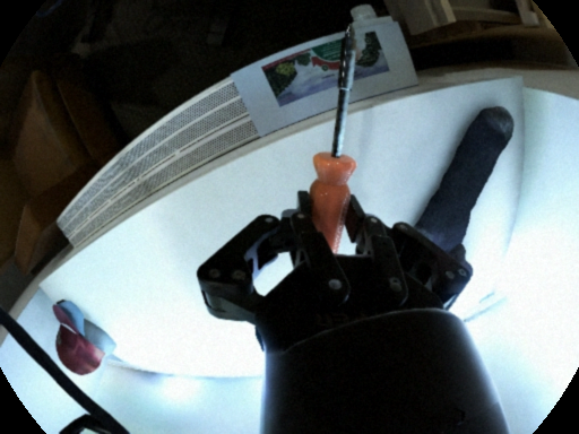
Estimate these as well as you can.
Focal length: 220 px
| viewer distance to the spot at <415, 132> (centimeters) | 19.6 |
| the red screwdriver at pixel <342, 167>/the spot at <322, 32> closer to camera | red screwdriver at pixel <342, 167> |
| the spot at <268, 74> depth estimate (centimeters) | 30.6 |
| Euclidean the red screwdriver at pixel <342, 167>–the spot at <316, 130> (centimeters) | 8.3 |
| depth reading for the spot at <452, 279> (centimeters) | 8.5 |
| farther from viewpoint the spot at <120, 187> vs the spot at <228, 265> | spot at <120, 187> |
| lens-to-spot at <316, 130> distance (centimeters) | 20.0 |
